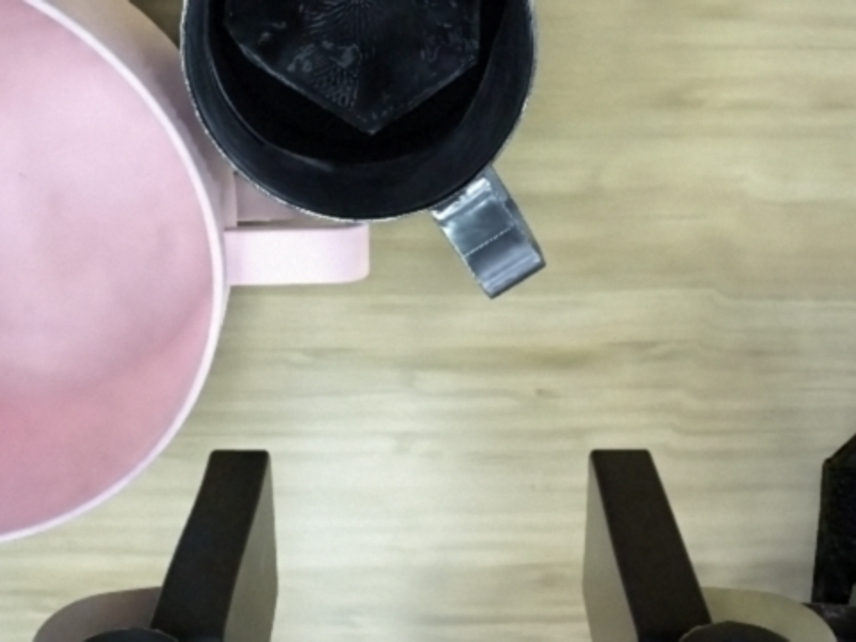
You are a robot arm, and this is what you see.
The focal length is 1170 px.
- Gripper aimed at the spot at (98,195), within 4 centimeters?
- No.
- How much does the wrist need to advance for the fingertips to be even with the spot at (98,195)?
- Only counting the approach direction, the spot at (98,195) is forward of the fingertip plane by 17.5 centimeters.
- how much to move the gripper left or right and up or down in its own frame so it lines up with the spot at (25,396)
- To center the spot at (25,396) on the tool axis, the gripper moves 10.6 centimeters left and 6.1 centimeters down.
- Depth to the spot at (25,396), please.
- The image puts the spot at (25,396) at a depth of 31.2 centimeters.
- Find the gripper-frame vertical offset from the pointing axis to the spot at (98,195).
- The gripper's vertical error to the spot at (98,195), expressed in its own frame, is 1.1 centimeters down.
